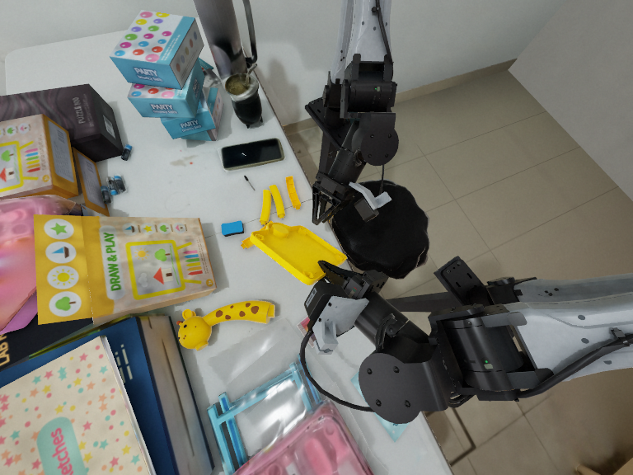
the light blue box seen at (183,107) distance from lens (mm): 487
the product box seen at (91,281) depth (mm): 338
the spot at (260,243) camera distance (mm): 330
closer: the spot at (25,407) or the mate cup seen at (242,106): spot at (25,407)
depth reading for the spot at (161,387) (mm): 359
